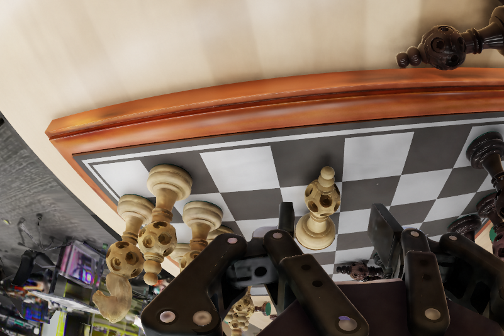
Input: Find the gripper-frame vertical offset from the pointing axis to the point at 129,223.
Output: 15 millimetres down
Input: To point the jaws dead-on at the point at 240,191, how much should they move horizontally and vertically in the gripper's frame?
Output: 56 millimetres left, 8 millimetres up
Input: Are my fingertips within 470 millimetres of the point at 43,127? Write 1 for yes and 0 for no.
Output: 1
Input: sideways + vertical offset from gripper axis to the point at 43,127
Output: 203 millimetres left, 56 millimetres up
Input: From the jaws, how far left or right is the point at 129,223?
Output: 137 millimetres left
